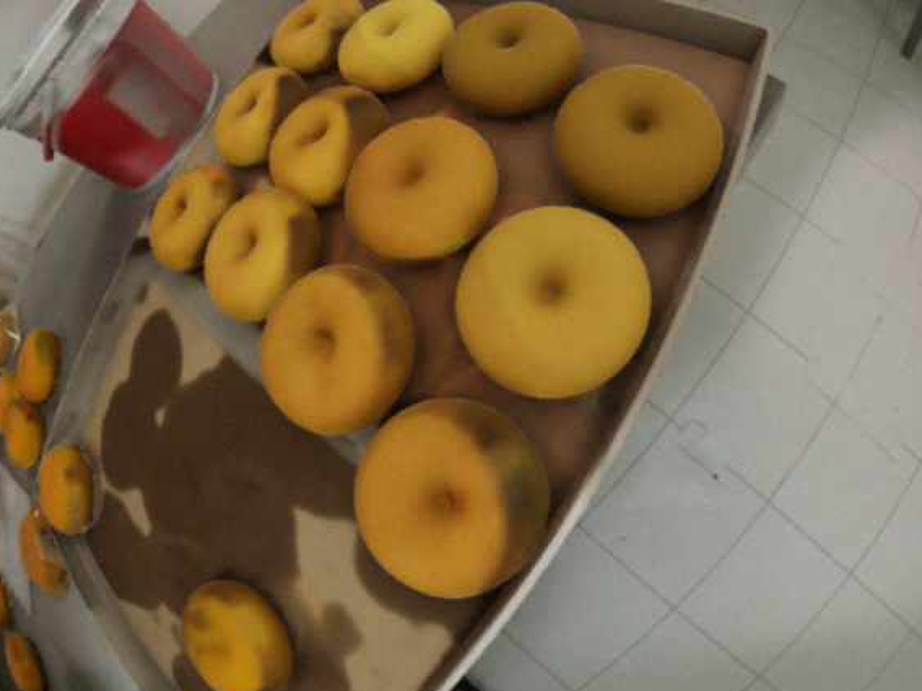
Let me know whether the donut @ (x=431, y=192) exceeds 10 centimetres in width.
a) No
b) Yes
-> a)
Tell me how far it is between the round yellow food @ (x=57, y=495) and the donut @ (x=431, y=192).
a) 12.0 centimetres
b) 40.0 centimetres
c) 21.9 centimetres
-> b)
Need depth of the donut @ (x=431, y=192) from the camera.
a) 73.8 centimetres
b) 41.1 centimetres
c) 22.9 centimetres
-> c)
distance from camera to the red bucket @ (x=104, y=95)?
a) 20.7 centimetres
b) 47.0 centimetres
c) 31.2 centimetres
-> c)
